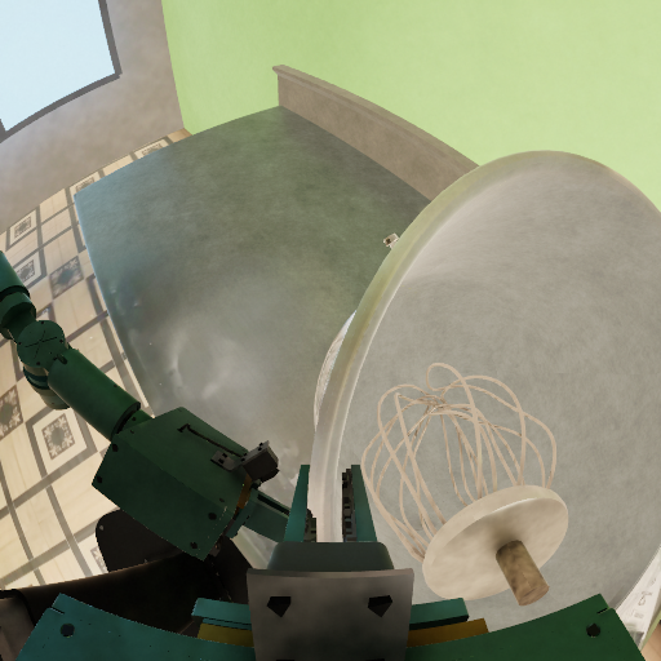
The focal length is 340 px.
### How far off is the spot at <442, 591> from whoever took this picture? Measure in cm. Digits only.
20.4

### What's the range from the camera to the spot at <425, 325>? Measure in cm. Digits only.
45.9

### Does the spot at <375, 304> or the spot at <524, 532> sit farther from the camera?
spot at <524, 532>

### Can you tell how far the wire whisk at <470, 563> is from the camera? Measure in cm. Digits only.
19.6

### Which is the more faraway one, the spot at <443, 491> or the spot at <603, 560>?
spot at <443, 491>

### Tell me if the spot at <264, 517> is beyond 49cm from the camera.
no

